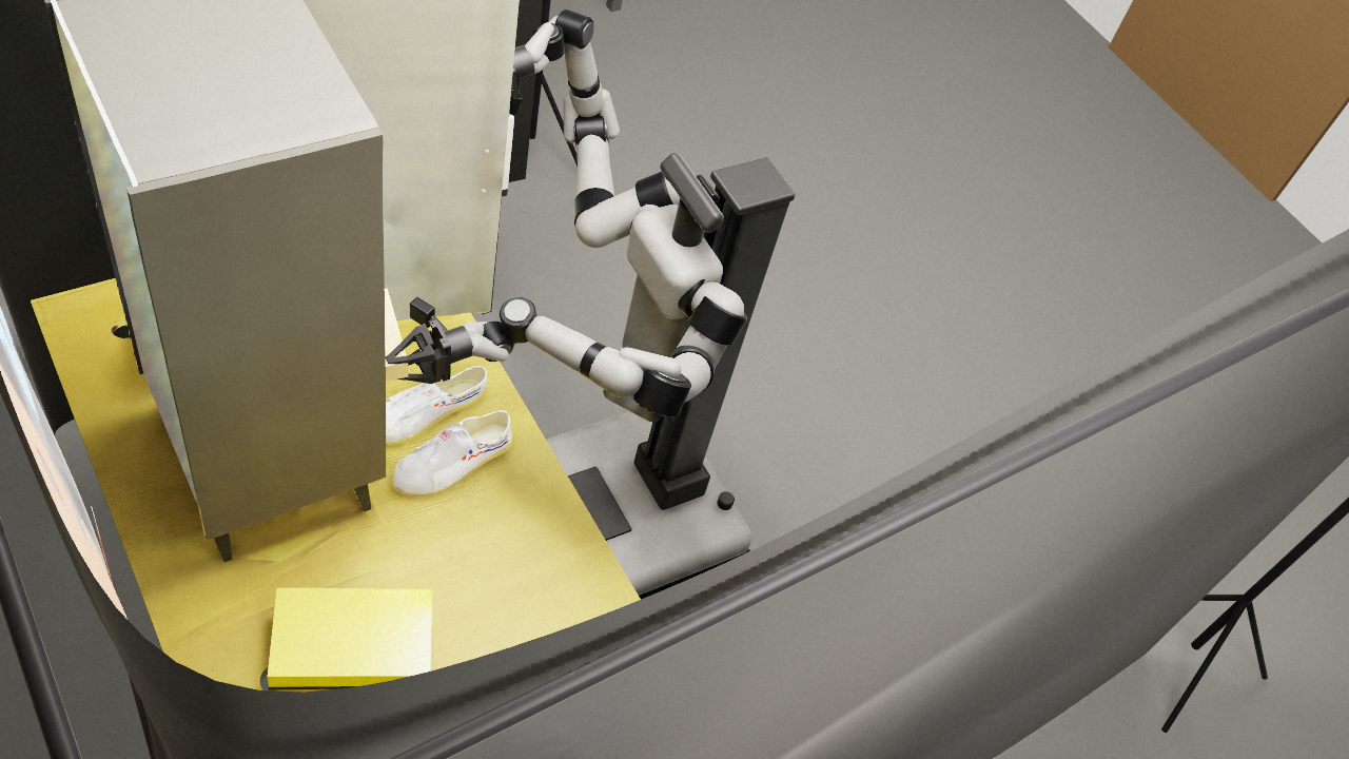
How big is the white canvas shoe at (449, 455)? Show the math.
Physical size ≈ 26.2 cm
Opposite edges: (398, 491), (509, 416)
Size in the image = √((509 − 398)² + (491 − 416)²) = 134 px
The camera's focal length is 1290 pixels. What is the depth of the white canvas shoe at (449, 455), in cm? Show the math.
Depth = focal length × physical size / size in the image = 1290 × 26.2 / 134 = 252.2 cm
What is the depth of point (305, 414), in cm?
207.0
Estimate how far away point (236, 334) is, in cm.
184.4
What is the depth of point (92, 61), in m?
1.685
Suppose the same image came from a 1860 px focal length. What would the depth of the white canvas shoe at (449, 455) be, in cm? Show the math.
Depth = focal length × physical size / size in the image = 1860 × 26.2 / 134 = 363.7 cm
